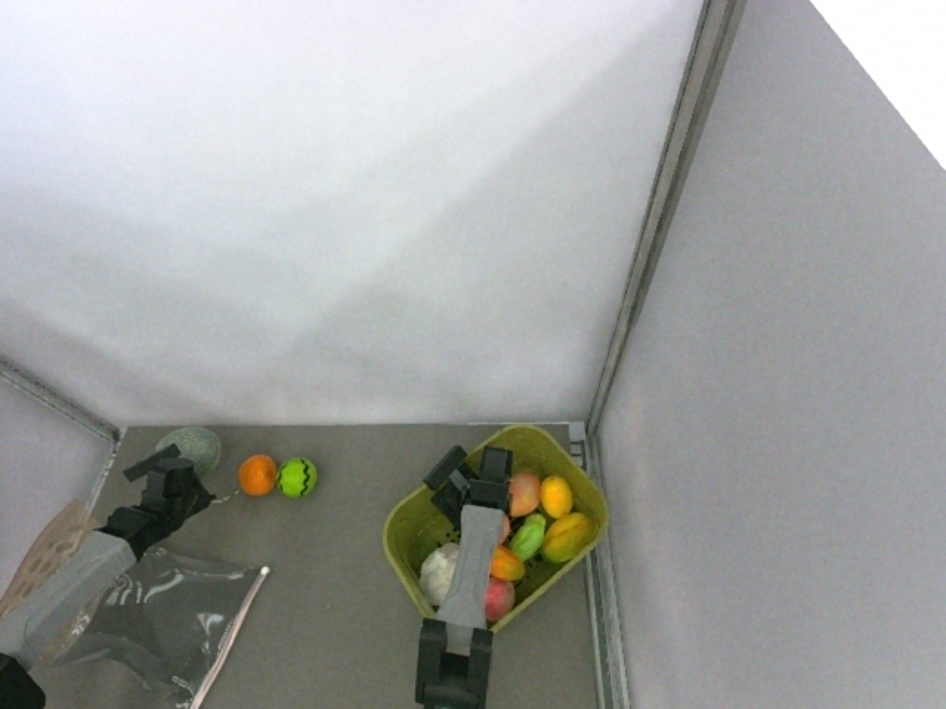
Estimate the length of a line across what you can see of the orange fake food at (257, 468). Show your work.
Real span ≈ 8.7 cm
Edge pixels: (257, 454), (257, 494)
Apparent span = 494 - 454 = 40 px
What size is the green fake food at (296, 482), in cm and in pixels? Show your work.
Real span ≈ 8.5 cm
Edge pixels: (296, 457), (296, 497)
Apparent span = 497 - 457 = 40 px
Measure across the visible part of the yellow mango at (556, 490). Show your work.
Real span ≈ 8.7 cm
Edge pixels: (556, 475), (556, 518)
Apparent span = 518 - 475 = 43 px
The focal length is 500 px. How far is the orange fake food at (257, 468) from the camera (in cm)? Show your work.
Distance from the camera = focal length · real span / apparent span = 500 · 8.7 / 40 = 108.8 cm
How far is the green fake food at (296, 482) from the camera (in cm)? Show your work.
Distance from the camera = focal length · real span / apparent span = 500 · 8.5 / 40 = 106.2 cm
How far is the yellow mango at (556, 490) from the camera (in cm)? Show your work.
Distance from the camera = focal length · real span / apparent span = 500 · 8.7 / 43 = 101.2 cm
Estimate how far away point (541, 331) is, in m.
0.903
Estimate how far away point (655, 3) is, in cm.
46.7
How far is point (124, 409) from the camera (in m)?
1.198
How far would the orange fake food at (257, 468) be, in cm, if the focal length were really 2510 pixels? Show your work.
Distance from the camera = focal length · real span / apparent span = 2510 · 8.7 / 40 = 545.9 cm
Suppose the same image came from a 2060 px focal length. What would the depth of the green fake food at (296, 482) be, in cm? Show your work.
Distance from the camera = focal length · real span / apparent span = 2060 · 8.5 / 40 = 437.8 cm
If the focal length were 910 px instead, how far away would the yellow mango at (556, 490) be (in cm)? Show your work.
Distance from the camera = focal length · real span / apparent span = 910 · 8.7 / 43 = 184.1 cm
